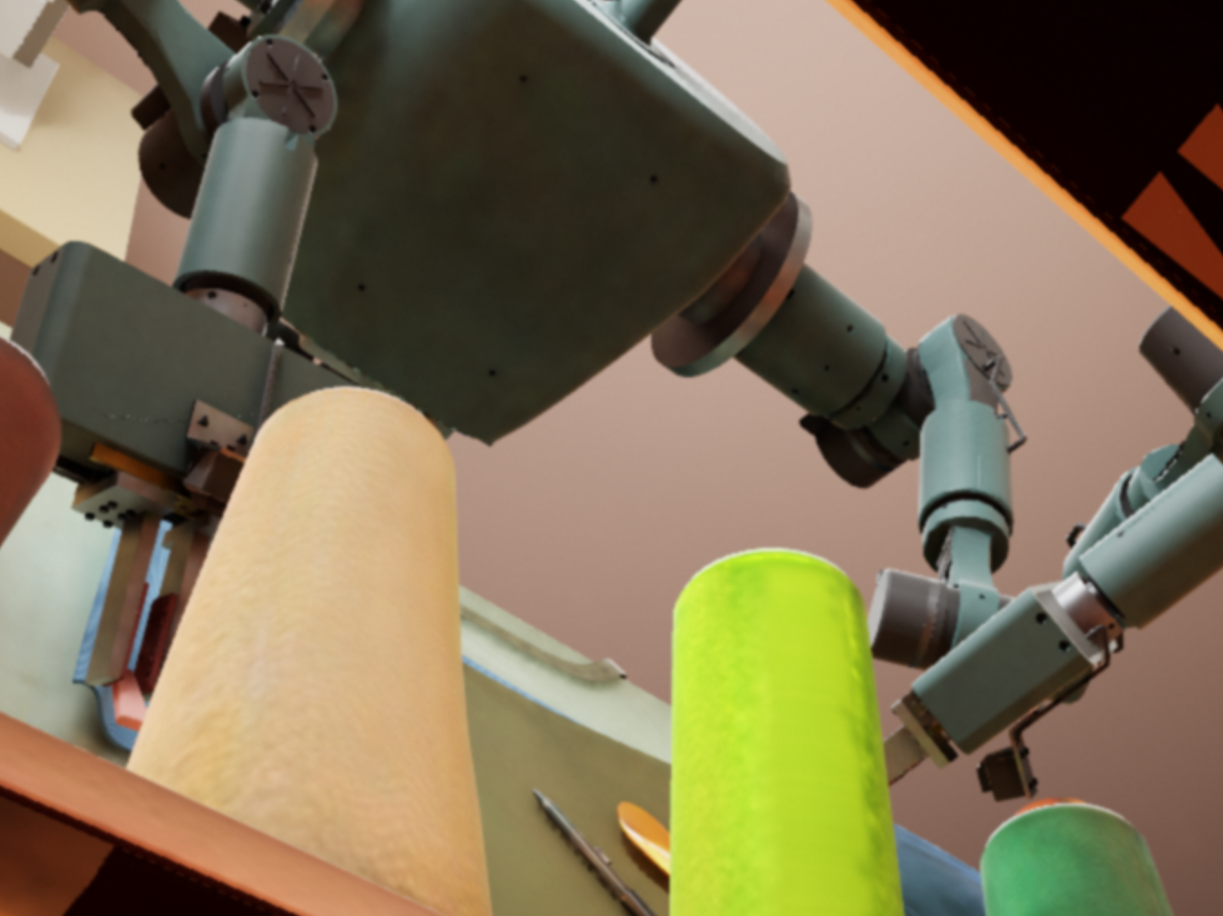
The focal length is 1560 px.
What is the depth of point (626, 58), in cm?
103.0
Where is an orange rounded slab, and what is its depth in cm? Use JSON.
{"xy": [659, 846], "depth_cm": 98.2}
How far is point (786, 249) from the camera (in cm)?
114.7
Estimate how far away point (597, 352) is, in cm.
114.9
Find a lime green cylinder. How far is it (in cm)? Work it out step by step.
Position in the image: (744, 782)
Edge pixels: (671, 789), (889, 789)
Size in pixels = 889 − 671 = 218 px
Real size ≈ 4.8 cm
Depth = focal length × real size ÷ size in pixels = 1560 × 4.8 ÷ 218 = 34.3 cm
